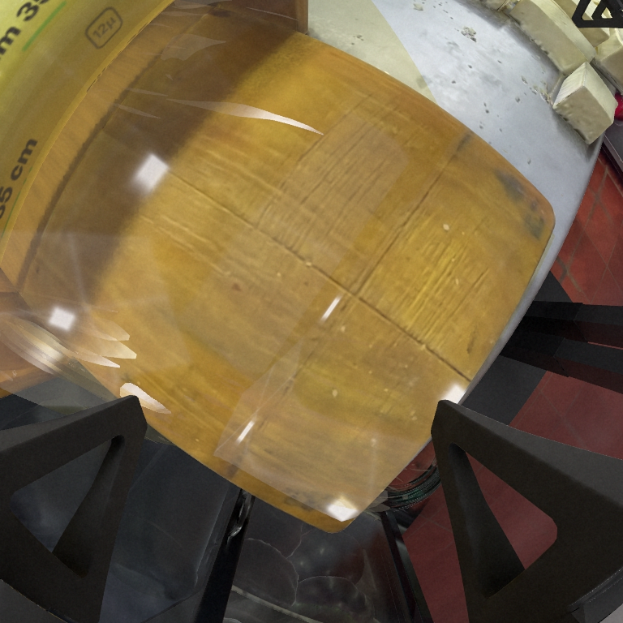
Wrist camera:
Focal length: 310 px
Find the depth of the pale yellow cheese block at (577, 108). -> 0.197 m
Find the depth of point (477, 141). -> 0.205 m
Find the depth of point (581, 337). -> 0.497 m
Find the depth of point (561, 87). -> 0.221 m
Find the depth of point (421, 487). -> 1.091 m
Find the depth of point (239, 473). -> 0.219 m
